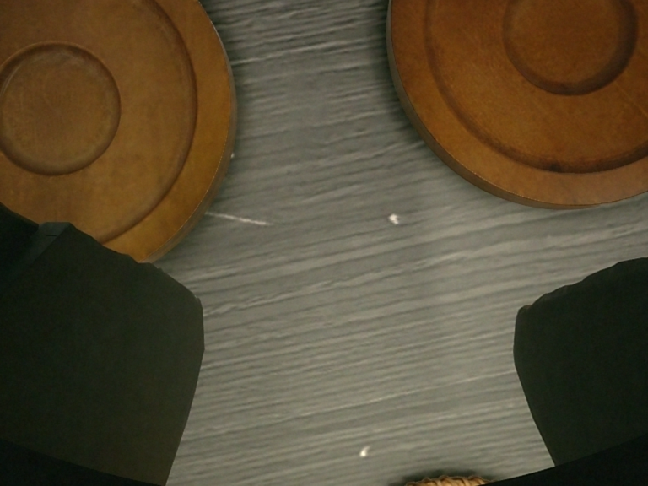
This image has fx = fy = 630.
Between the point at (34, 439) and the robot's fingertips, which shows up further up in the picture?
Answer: the robot's fingertips
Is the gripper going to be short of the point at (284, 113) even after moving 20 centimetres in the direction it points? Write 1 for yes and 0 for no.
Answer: 0
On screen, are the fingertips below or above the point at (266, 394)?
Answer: above
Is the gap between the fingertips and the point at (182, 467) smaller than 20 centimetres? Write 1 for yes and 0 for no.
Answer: 1
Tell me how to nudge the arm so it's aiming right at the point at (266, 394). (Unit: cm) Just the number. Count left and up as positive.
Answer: [2.4, -7.8]
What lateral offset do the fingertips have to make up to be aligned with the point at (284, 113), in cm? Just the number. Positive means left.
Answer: 1.8
